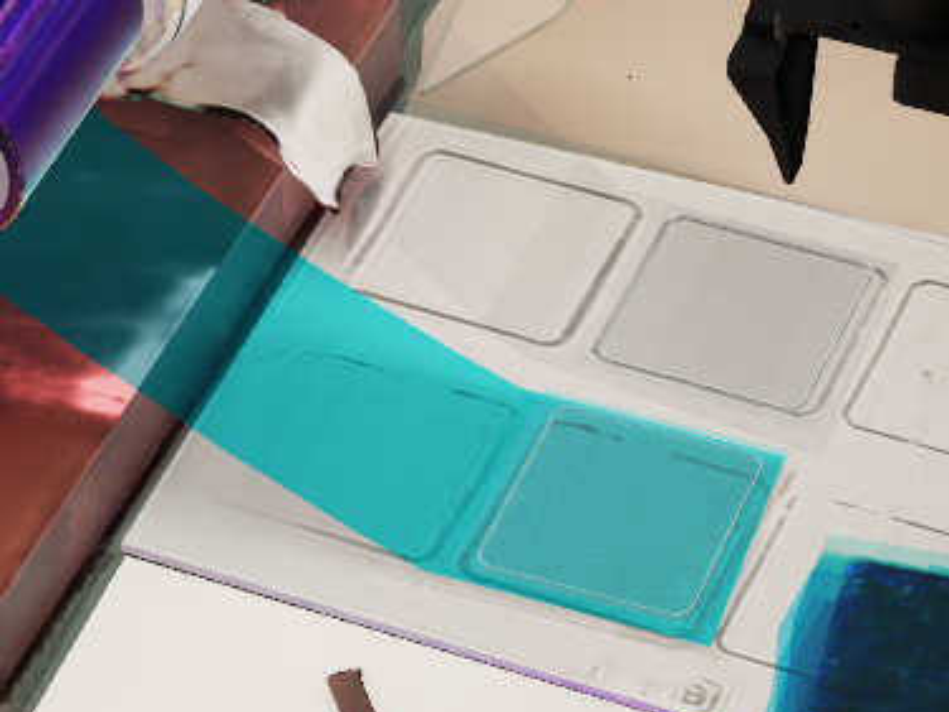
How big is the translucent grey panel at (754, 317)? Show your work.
Physical span ≈ 12.3 cm
Opposite edges: (621, 280), (857, 347)
Span in pixels = sqrt((857 - 621)^2 + (347 - 280)^2) = 245 px
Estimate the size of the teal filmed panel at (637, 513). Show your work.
Physical span ≈ 12.3 cm
Opposite edges: (497, 476), (746, 542)
Span in pixels = sqrt((746 - 497)^2 + (542 - 476)^2) = 258 px
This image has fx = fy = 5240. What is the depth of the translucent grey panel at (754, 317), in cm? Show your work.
Distance from the camera = focal length * physical span / span in pixels = 5240 * 12.3 / 245 = 263.1 cm
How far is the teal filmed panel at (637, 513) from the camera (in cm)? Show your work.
Distance from the camera = focal length * physical span / span in pixels = 5240 * 12.3 / 258 = 249.8 cm
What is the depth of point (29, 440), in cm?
238.3
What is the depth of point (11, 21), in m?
2.318
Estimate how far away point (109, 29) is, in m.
2.369
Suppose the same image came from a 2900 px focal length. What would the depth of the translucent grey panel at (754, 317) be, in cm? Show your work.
Distance from the camera = focal length * physical span / span in pixels = 2900 * 12.3 / 245 = 145.6 cm
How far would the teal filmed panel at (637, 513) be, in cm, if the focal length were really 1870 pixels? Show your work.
Distance from the camera = focal length * physical span / span in pixels = 1870 * 12.3 / 258 = 89.2 cm
